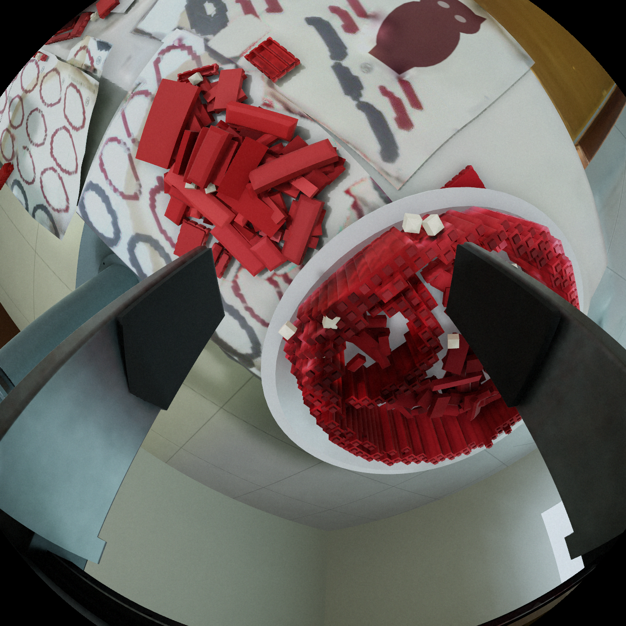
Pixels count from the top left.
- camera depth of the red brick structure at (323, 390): 17.0 centimeters
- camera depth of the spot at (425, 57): 11.2 centimeters
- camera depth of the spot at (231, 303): 21.8 centimeters
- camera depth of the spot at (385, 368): 22.3 centimeters
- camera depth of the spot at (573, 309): 3.6 centimeters
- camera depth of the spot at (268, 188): 15.3 centimeters
